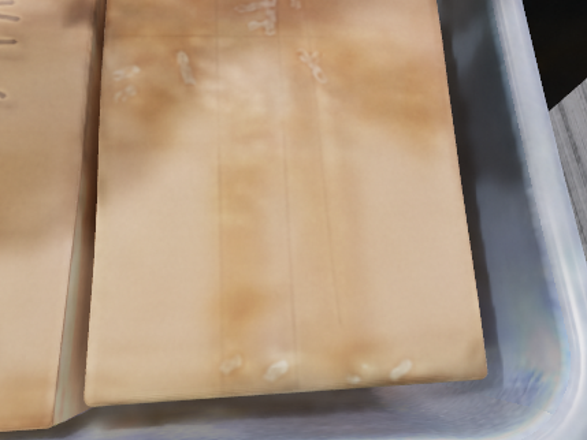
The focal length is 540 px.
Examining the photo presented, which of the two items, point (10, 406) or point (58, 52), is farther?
point (58, 52)

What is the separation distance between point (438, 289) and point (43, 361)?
0.164 meters

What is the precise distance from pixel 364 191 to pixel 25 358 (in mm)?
156

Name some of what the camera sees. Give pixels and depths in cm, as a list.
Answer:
- carton (323, 161): 24.6 cm

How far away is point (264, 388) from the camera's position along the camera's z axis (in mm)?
214

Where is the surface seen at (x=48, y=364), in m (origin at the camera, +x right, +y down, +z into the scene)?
(-0.098, 0.057, 0.220)

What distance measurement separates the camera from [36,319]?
0.734 feet

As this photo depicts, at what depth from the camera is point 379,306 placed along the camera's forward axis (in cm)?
22.9

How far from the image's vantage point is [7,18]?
0.814ft

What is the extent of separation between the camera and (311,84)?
254 millimetres

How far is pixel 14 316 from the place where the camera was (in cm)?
22.3

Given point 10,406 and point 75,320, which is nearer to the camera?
point 10,406

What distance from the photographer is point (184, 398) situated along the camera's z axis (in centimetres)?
21.2

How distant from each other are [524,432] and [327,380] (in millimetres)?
87

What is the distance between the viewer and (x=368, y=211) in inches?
9.54

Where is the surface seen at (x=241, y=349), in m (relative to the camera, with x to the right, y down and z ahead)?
(-0.021, 0.051, 0.219)

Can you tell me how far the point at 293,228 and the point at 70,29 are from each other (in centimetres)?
14.0
